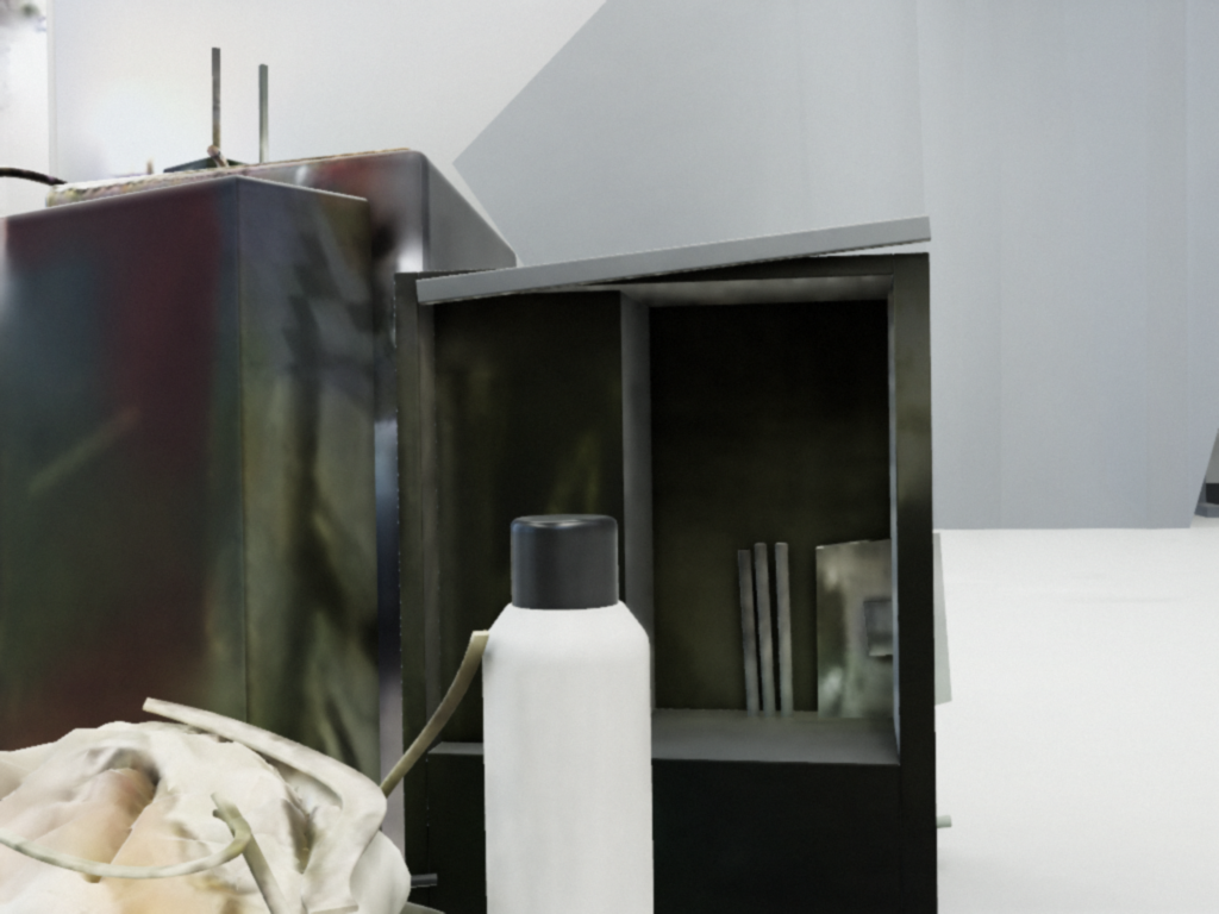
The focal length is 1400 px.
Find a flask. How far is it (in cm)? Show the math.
Position in the image: (542, 683)
Opposite edges: (483, 716), (649, 713)
Apparent span = sqrt((649 - 483)^2 + (716 - 713)^2) = 166 px
Real span ≈ 7.5 cm
Distance from the camera = focal length * real span / apparent span = 1400 * 7.5 / 166 = 63.3 cm
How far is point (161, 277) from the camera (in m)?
0.872
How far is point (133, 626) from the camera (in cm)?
89.4
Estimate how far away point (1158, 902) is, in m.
0.854
